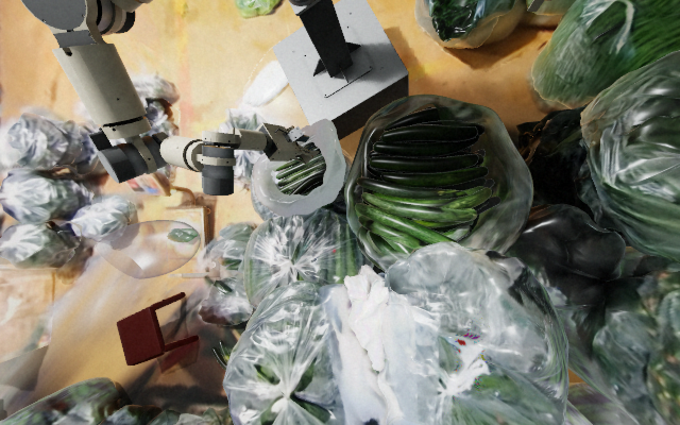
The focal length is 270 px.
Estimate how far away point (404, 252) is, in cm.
71.7
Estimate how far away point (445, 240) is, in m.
0.67
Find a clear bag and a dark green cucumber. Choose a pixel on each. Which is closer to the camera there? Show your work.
Clear bag: at (148, 252), depth ≈ 139.5 cm
Dark green cucumber: at (465, 131), depth ≈ 69.0 cm
Depths: 69.0 < 139.5
Closer: dark green cucumber
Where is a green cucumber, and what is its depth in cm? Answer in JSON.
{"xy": [421, 234], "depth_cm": 68.8}
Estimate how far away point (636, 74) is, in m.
0.68
